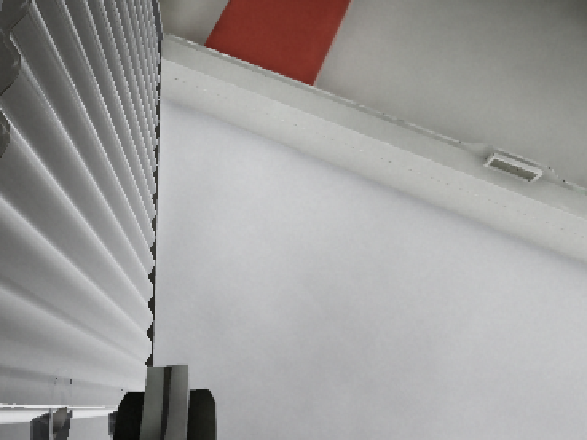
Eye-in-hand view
depth at the surface at (366, 174) ... 33.5 cm.
the surface at (397, 306) camera distance ... 32.1 cm.
the surface at (539, 385) range from camera ... 31.8 cm.
distance from camera to the surface at (469, 402) ... 31.2 cm.
the surface at (399, 204) distance from lens ... 33.7 cm.
the surface at (493, 423) depth (from camera) ... 31.1 cm.
measured distance the surface at (399, 204) to the surface at (366, 174) ... 2.4 cm.
